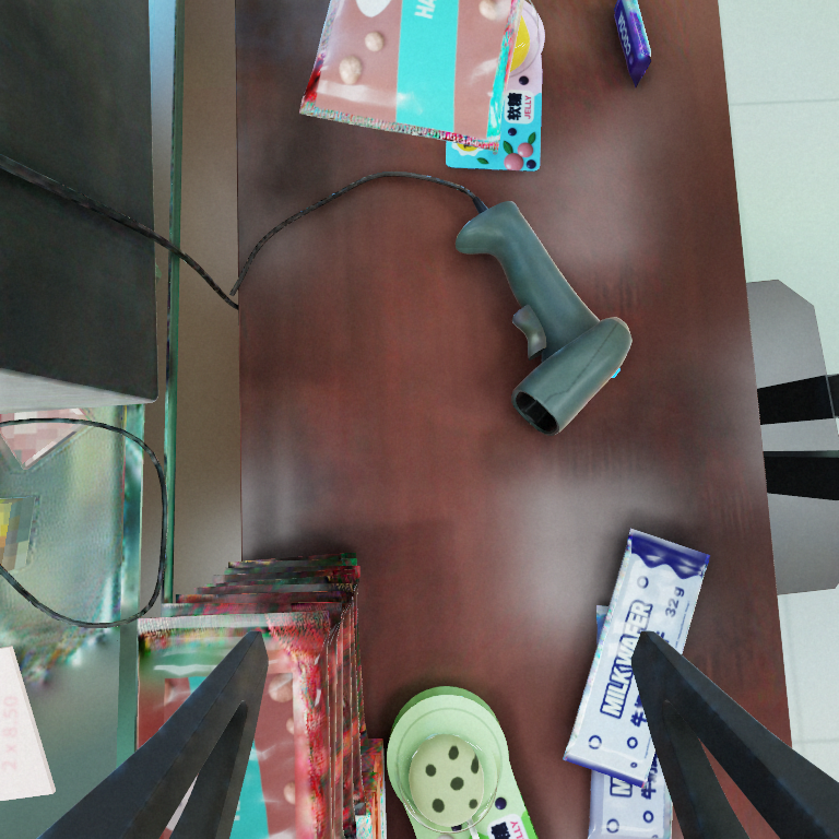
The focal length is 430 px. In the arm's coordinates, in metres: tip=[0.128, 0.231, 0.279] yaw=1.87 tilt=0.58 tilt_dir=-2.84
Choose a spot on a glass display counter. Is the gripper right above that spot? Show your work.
Glass display counter: at (95, 531)
Where the gripper would land: (430, 522)
Offset right in the image: about -0.176 m
Offset up in the image: about 0.010 m, after correcting for the viewing angle (in raw pixels, the point is below the landing spot)
Image right, in the arm's axes = (cos(yaw), sin(yaw)) = (cos(1.87), sin(1.87)) = (-0.295, 0.956)
Image up, in the arm's axes = (-sin(yaw), cos(yaw)) = (-0.956, -0.295)
Move = offset right * image right + offset up * image up = -0.176 * (-0.295, 0.956) + 0.010 * (-0.956, -0.295) = (0.042, -0.171) m
New position = tip + move = (0.128, 0.231) + (0.042, -0.171) = (0.170, 0.060) m
Distance to move = sqrt(0.042^2 + (-0.171)^2) = 0.176 m
Lined up (within 0.02 m)? 0.176 >= 0.02, so no
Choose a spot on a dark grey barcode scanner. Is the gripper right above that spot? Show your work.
Dark grey barcode scanner: at (577, 343)
Where the gripper would land: (430, 522)
Offset right in the image: about 0.092 m
Offset up in the image: about 0.122 m
Image right, in the arm's axes = (cos(yaw), sin(yaw)) = (cos(1.87), sin(1.87)) = (-0.295, 0.956)
Image up, in the arm's axes = (-sin(yaw), cos(yaw)) = (-0.956, -0.295)
Move = offset right * image right + offset up * image up = 0.092 * (-0.295, 0.956) + 0.122 * (-0.956, -0.295) = (-0.144, 0.052) m
New position = tip + move = (0.128, 0.231) + (-0.144, 0.052) = (-0.016, 0.283) m
Distance to move = sqrt((-0.144)^2 + 0.052^2) = 0.153 m
Lined up (within 0.02 m)? 0.153 >= 0.02, so no
